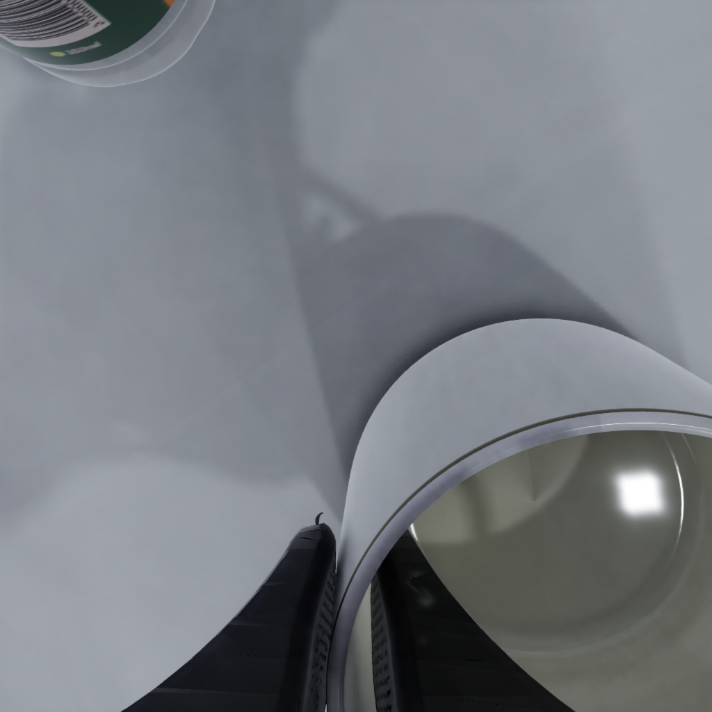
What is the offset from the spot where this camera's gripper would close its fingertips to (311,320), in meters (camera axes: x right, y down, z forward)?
(-0.011, -0.048, 0.057)

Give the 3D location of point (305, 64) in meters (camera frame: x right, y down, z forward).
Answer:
(-0.013, -0.074, 0.169)

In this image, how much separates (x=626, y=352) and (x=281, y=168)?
9.9 cm

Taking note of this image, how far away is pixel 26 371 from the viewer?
0.185 meters

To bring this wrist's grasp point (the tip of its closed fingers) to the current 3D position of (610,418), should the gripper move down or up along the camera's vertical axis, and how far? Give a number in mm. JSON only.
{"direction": "up", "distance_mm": 31}

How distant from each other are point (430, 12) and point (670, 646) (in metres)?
0.164

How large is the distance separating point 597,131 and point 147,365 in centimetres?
13.2

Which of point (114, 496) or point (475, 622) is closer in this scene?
point (475, 622)

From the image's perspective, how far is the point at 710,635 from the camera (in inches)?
5.82

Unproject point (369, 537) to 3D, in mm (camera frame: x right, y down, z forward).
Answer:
(2, 25, 92)

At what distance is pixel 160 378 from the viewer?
0.598 feet

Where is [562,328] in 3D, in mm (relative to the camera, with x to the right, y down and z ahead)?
(44, -6, 142)

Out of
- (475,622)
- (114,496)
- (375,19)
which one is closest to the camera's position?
(475,622)

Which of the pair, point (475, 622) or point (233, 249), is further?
point (233, 249)

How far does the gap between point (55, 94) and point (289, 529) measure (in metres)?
0.132

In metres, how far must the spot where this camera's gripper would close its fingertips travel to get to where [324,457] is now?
0.063

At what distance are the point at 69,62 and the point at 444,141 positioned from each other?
3.50 inches

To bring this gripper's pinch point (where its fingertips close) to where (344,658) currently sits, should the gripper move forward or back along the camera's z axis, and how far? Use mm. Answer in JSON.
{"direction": "back", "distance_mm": 30}

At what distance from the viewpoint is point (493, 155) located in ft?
0.552

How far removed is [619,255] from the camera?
169mm

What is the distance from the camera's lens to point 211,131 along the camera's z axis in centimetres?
17.3

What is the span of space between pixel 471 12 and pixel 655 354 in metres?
0.096

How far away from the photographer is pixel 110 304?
18.1cm

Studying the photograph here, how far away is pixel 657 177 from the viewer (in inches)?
6.54

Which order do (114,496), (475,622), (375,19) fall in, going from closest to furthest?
(475,622) → (375,19) → (114,496)

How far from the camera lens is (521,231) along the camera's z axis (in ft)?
0.558
